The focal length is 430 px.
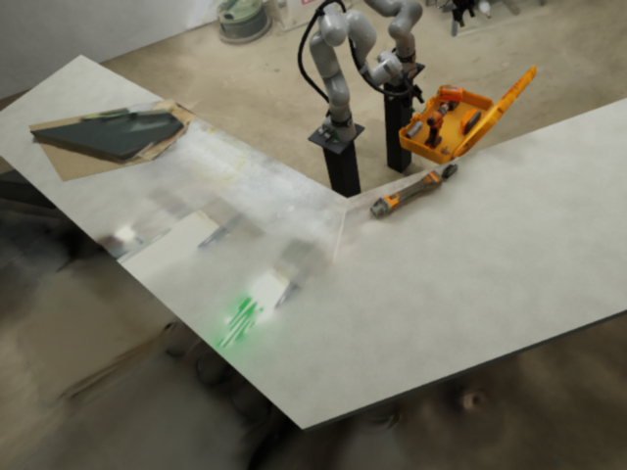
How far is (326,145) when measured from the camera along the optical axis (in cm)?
246.6

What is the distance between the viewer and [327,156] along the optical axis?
2.630 metres

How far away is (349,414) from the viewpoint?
5.135ft

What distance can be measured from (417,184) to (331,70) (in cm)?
69.4

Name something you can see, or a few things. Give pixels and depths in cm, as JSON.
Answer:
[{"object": "orange battery pack", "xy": [457, 95], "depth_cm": 244.5}, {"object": "angle grinder", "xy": [394, 200], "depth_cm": 191.8}, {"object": "cordless drill", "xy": [439, 113], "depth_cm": 226.8}]

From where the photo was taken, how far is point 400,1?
2.376 meters

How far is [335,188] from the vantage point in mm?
2883

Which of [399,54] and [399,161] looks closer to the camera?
[399,54]

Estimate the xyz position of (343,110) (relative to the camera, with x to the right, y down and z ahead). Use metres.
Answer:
(0.157, -0.657, 2.272)

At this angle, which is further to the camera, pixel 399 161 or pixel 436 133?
pixel 399 161

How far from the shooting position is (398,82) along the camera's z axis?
224.7cm

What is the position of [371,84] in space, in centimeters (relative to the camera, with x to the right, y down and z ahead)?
(29.0, -74.9, 215.3)

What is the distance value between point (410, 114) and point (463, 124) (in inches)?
26.59

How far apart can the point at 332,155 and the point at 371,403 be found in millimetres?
1504

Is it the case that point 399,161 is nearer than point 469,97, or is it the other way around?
point 469,97

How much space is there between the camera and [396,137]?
309.0cm

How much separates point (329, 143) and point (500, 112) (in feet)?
2.967

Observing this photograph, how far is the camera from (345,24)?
1.898m
